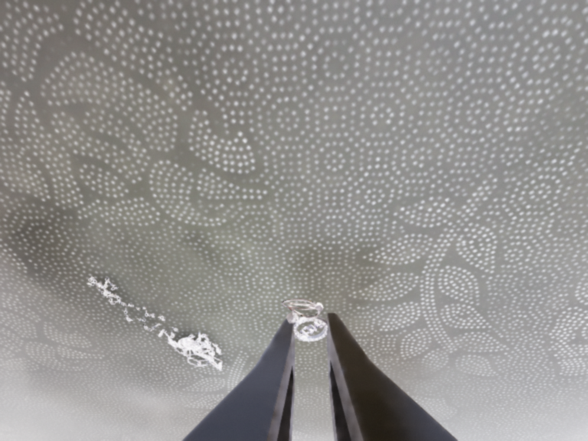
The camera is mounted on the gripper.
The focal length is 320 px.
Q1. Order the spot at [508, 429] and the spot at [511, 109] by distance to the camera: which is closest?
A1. spot at [511, 109]

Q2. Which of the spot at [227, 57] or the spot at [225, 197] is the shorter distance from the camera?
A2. spot at [227, 57]

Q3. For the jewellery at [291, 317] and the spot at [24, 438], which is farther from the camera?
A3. spot at [24, 438]

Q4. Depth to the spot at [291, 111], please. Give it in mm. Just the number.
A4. 116

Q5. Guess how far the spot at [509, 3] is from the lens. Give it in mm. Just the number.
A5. 96

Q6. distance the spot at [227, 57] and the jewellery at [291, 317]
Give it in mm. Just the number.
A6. 90

